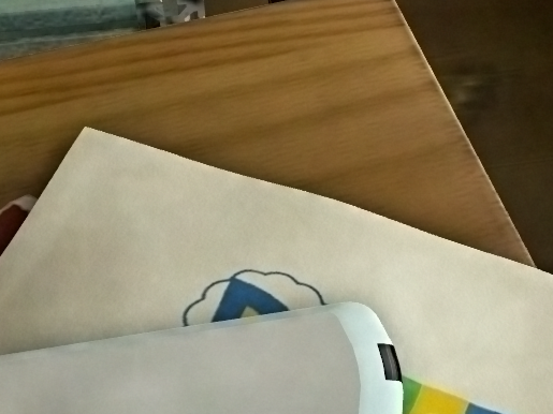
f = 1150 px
Pixel x=510, y=90 sits deeper in the scene than pixel x=88, y=326, by 54 in.
Pixel x=510, y=90 and pixel x=493, y=158 sit about 5 in from each other.
distance from pixel x=454, y=108 to pixel x=271, y=378 is roughly 55 in
Taking depth into account, pixel x=308, y=407 and pixel x=267, y=98 are 5 in apart.
